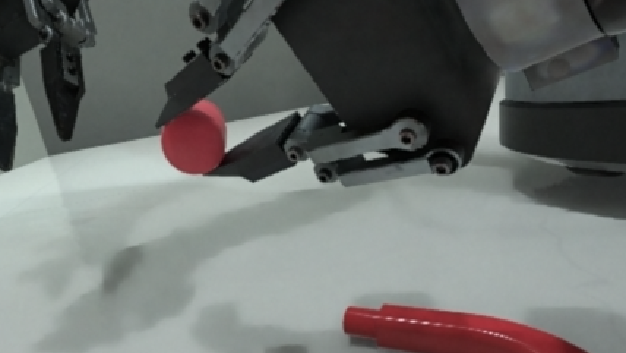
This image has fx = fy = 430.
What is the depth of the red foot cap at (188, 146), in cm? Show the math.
True size: about 3.1 cm
Edge pixels: (167, 161), (225, 123)
Size in pixels = sqrt((225 - 167)^2 + (161 - 123)^2) = 69 px
Depth = focal length * true size / size in pixels = 430 * 3.1 / 69 = 19.3 cm
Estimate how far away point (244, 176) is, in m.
0.180
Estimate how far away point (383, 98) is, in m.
0.124
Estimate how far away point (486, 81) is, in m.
0.109
